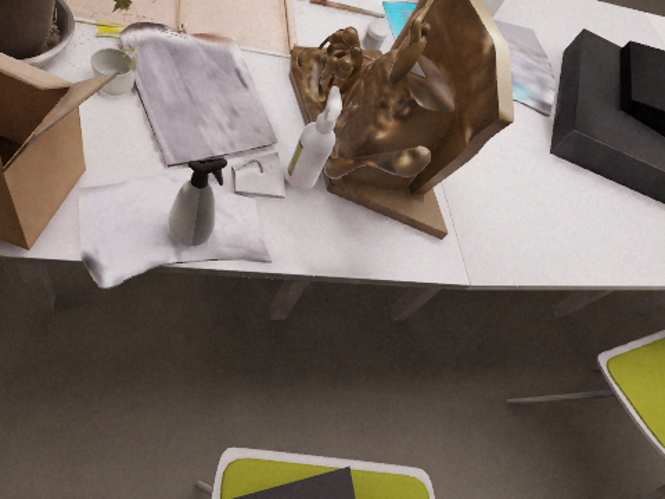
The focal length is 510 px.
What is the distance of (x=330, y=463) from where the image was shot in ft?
3.66

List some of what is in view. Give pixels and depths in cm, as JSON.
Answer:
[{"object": "bronze sculpture", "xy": [396, 142], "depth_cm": 100.3}, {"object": "whitish flat square", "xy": [247, 182], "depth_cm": 101.5}, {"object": "large black flat box", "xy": [578, 139], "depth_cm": 138.3}]

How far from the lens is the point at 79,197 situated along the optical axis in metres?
0.90

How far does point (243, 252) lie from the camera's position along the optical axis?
0.95 meters

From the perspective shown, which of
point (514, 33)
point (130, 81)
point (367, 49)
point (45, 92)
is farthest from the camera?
point (514, 33)

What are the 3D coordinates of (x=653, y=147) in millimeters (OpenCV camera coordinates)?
(882, -281, 1449)

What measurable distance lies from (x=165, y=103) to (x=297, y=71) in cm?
34.0

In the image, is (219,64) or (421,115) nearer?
(421,115)

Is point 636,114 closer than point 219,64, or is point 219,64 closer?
point 219,64

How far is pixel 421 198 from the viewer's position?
114.9cm

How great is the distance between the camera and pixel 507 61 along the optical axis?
920mm

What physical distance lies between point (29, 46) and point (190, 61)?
0.32 metres

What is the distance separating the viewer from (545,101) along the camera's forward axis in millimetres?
1542

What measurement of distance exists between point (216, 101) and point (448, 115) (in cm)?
50.2

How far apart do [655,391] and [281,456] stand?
1.14 meters

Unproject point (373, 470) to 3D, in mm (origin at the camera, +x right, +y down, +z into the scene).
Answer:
(90, 495, 1139)

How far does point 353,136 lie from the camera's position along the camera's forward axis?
1.04 metres

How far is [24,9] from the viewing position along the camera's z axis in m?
0.88
